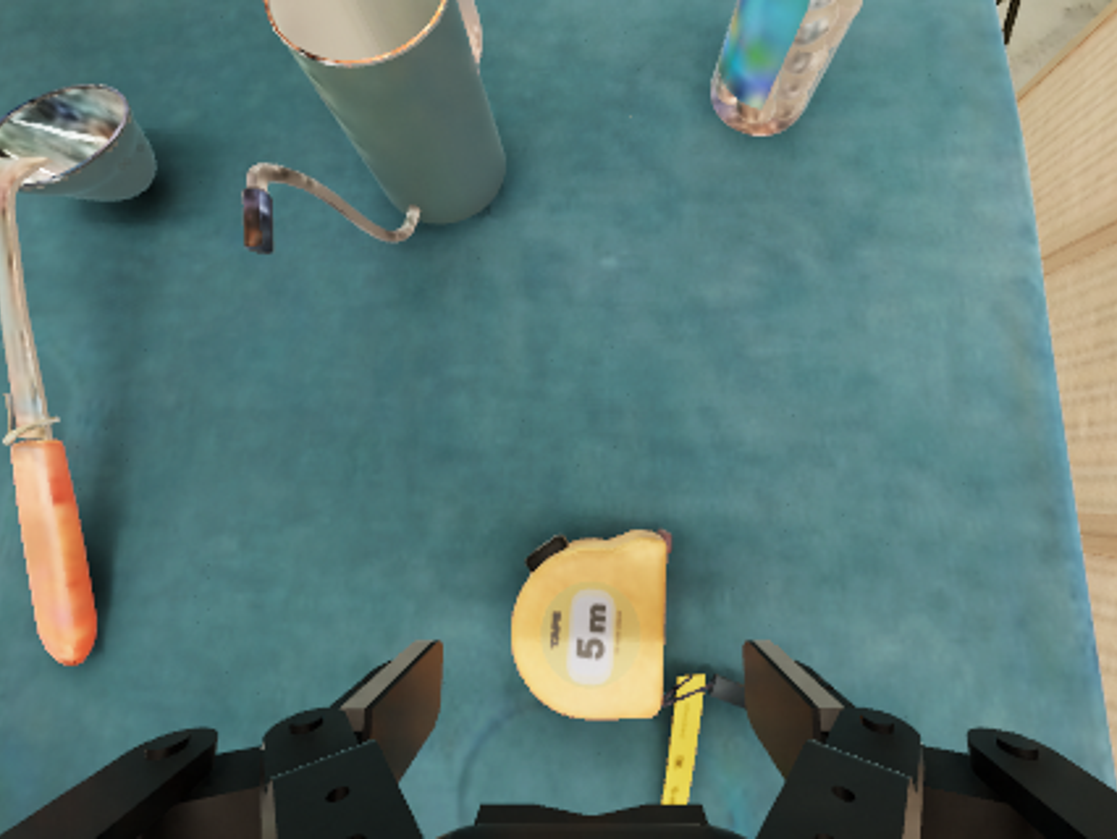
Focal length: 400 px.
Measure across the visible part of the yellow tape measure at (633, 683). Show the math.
True size ≈ 12.2 cm
Endpoints: (562, 535), (688, 796)
Size in the image = √((688 − 562)² + (796 − 535)²) = 290 px
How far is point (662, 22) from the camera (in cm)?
23.1
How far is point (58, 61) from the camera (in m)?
0.23
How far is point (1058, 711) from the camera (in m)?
0.17
